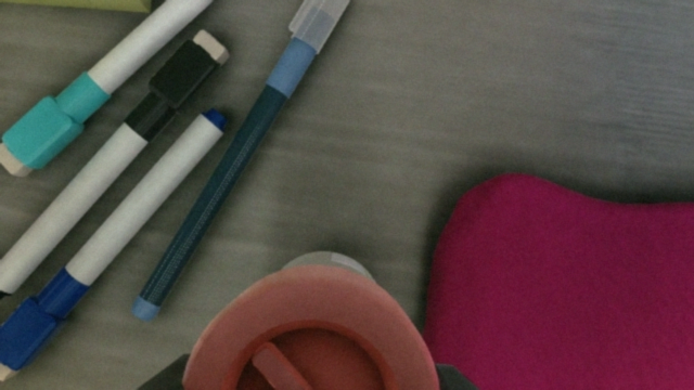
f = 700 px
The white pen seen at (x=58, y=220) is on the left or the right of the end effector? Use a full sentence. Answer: With respect to the fingers, the white pen seen at (x=58, y=220) is located on the left.
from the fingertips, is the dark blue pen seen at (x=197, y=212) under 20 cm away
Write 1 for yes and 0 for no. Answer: 1
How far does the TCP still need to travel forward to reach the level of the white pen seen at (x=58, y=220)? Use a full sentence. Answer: Along the tool axis, the white pen seen at (x=58, y=220) sits beyond the tool tip by 8.0 cm.
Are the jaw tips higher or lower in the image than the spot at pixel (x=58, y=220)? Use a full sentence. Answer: In the image, the jaw tips appear lower than the spot at pixel (x=58, y=220).
